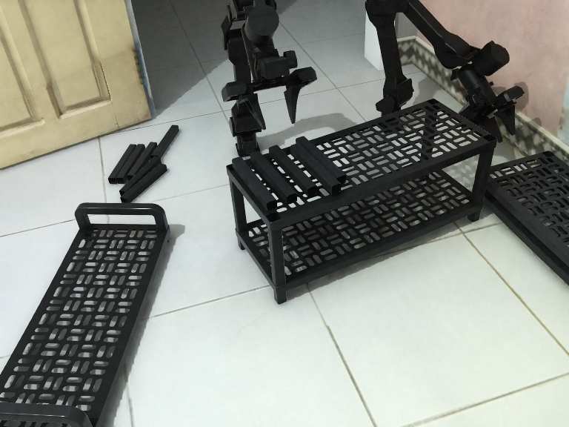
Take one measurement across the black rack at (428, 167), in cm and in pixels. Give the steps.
True span ≈ 59.6 cm
Edge pixels: (237, 239), (492, 157)
Apparent span = √((492 - 237)² + (239 - 157)²) = 268 px
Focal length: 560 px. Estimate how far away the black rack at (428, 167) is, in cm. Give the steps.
Distance from the camera = focal length · true span / apparent span = 560 · 59.6 / 268 = 124.5 cm
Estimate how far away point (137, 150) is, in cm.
165.6
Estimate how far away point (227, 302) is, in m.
1.208
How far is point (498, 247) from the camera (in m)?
1.294
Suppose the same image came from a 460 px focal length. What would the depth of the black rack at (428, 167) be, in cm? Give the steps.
Distance from the camera = focal length · true span / apparent span = 460 · 59.6 / 268 = 102.3 cm
